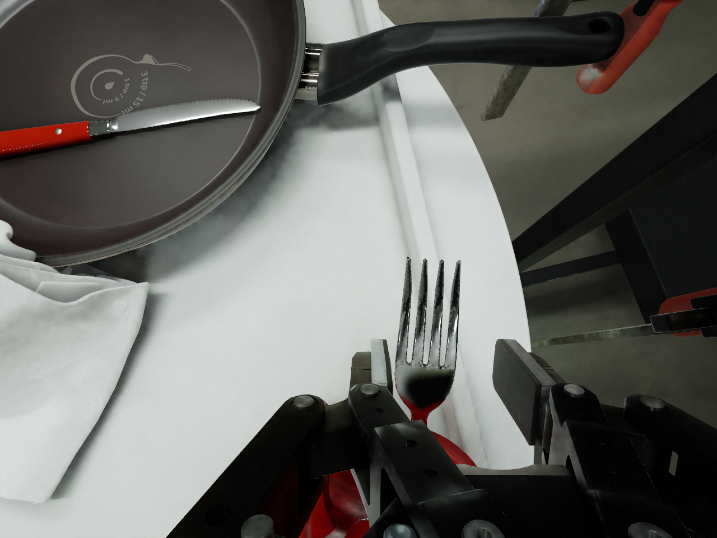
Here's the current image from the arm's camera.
The TCP must translate sideways to align with the knife @ (101, 128), by 22 cm left.
In the end effector's own frame, reaching the spot at pixel (283, 75) takes a move of 9 cm left, 14 cm up and 18 cm forward.
In the comparison of the spot at pixel (399, 78) and the spot at pixel (383, 300), the gripper's nearest is the spot at pixel (383, 300).
According to the wrist camera, the knife @ (101, 128) sits relative to the claw's center line at 10 cm up.
